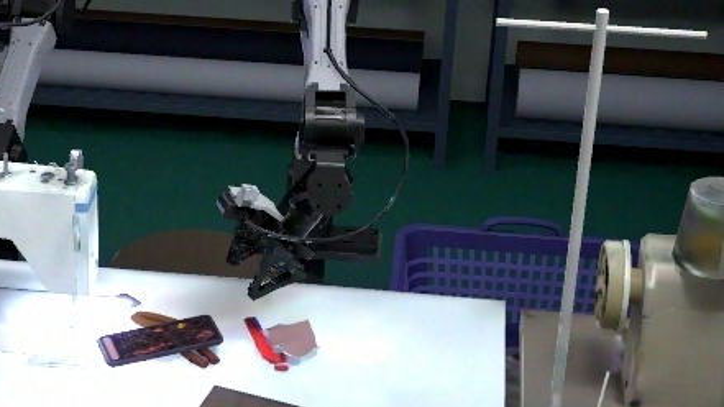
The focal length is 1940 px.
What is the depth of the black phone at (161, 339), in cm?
268.0
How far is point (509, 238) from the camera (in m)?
3.349
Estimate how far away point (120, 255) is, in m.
3.516
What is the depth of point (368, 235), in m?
2.911
